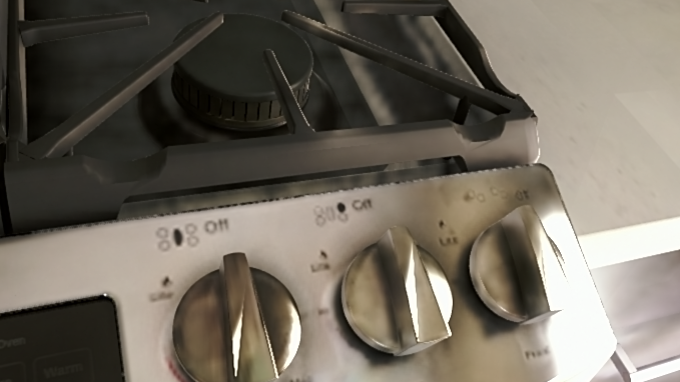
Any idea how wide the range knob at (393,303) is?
0.051m
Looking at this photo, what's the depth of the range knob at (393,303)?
0.285m
